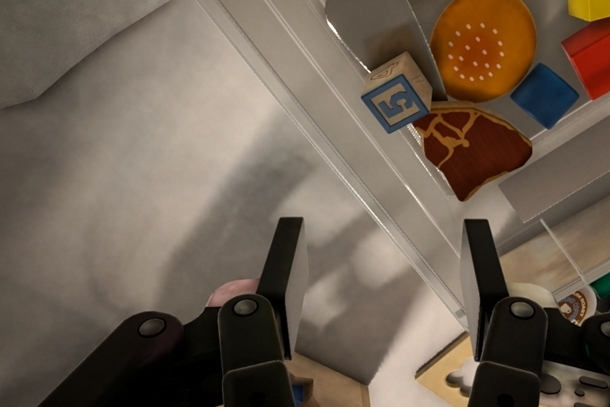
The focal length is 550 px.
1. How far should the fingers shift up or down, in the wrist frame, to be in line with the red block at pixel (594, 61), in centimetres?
up: 0.5
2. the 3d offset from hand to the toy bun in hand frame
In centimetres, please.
right: 6.5; up: 0.0; forward: 19.0
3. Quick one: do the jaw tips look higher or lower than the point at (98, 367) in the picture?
Higher
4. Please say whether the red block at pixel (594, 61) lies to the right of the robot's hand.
Yes
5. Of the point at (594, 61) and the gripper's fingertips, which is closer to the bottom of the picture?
The gripper's fingertips
